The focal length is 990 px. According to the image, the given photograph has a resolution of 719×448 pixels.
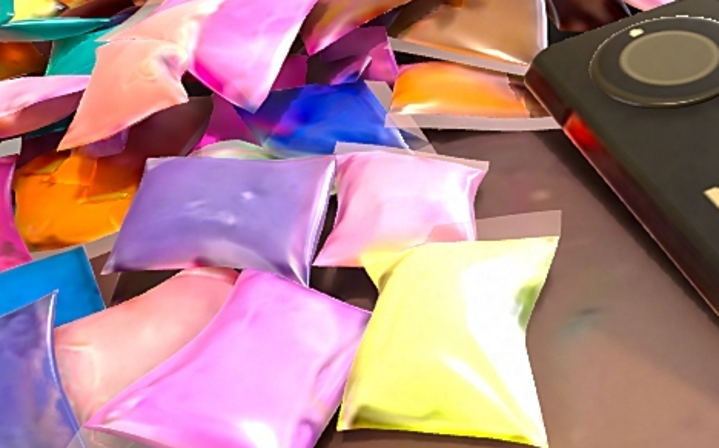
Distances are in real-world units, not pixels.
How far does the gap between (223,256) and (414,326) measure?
73 millimetres

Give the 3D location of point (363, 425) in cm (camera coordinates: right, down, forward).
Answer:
(0.1, 4.9, 24.2)

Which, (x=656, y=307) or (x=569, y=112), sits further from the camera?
(x=569, y=112)

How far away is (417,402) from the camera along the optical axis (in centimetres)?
23.8

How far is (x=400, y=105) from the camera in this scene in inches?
13.81

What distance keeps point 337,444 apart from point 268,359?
0.089 feet

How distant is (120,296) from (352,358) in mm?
99

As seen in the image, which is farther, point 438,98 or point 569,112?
point 438,98

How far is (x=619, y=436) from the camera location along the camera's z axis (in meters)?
0.230

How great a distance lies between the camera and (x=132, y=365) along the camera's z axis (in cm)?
26.8

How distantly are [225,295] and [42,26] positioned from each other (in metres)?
0.164

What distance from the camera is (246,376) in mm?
242

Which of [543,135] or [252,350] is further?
[543,135]

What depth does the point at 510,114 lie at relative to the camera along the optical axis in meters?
0.352

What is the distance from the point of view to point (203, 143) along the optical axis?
1.201ft

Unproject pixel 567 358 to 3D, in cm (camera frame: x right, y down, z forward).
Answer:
(5.4, 3.5, 25.5)

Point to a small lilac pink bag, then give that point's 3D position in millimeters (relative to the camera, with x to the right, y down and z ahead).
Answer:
[280,395], at (-19, 41, 238)

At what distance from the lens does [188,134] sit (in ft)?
1.188
